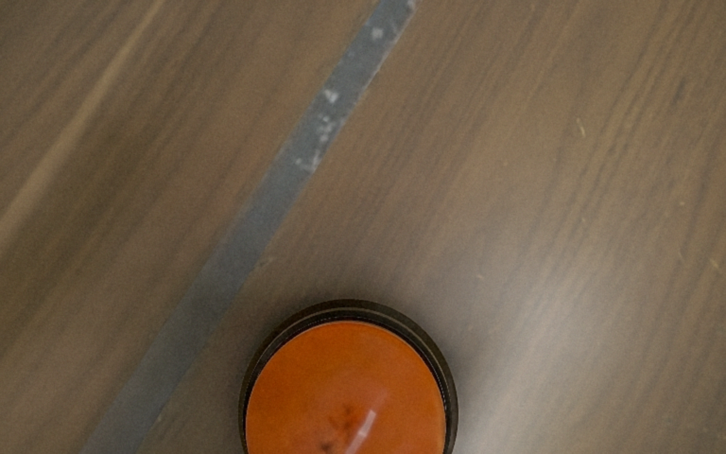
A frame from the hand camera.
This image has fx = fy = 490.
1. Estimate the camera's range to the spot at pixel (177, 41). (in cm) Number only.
23.0
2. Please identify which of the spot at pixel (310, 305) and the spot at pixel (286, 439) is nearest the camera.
spot at pixel (286, 439)
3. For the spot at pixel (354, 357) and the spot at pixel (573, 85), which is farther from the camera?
spot at pixel (573, 85)
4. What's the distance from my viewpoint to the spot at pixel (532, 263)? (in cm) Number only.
21.4
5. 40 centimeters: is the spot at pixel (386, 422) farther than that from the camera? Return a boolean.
False
